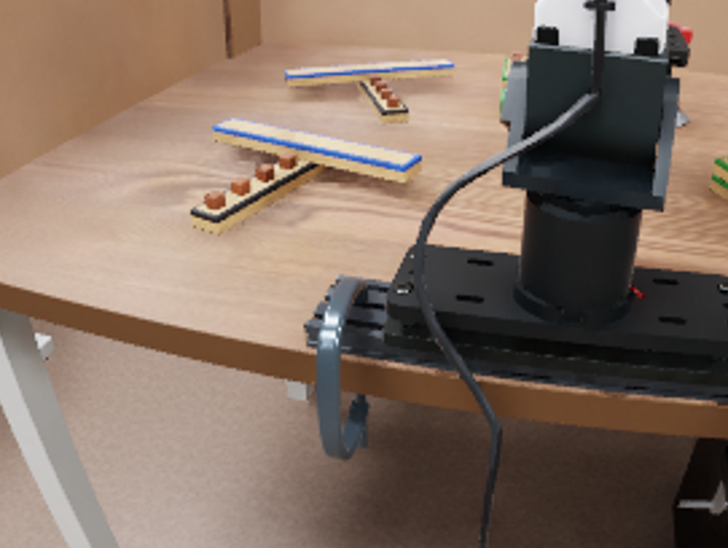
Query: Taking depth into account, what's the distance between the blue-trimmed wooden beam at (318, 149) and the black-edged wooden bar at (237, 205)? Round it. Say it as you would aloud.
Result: ten centimetres
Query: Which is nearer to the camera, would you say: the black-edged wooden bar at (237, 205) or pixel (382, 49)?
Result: the black-edged wooden bar at (237, 205)
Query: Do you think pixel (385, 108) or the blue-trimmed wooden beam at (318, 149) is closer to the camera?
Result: the blue-trimmed wooden beam at (318, 149)
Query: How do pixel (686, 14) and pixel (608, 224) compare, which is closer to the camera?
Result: pixel (608, 224)
